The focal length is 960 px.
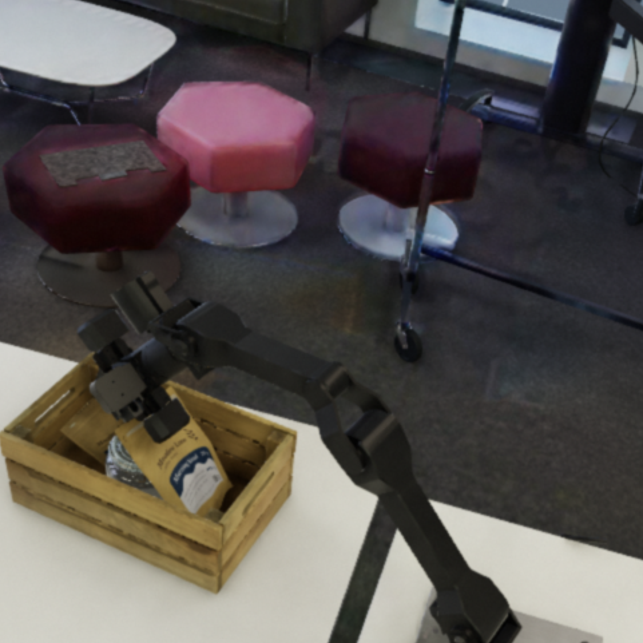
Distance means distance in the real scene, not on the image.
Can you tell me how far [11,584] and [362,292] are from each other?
6.694 ft

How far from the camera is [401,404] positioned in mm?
2773

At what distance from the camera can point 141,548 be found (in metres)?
1.33

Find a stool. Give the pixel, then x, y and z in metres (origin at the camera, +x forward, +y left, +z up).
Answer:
(86, 243), at (2.842, 0.675, 0.215)

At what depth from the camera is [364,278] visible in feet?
10.72

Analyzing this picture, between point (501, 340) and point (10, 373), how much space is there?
70.81 inches

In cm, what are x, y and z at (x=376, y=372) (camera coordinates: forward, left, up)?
(287.9, -16.6, -15.6)

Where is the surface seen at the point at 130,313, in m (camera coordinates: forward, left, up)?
(1.215, 0.237, 0.007)

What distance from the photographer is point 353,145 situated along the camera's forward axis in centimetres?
319.6

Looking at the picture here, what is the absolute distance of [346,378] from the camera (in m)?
1.10

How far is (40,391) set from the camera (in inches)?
63.61

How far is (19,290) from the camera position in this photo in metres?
3.04

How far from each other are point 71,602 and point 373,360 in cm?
173.7

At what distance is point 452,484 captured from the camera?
2.53 metres
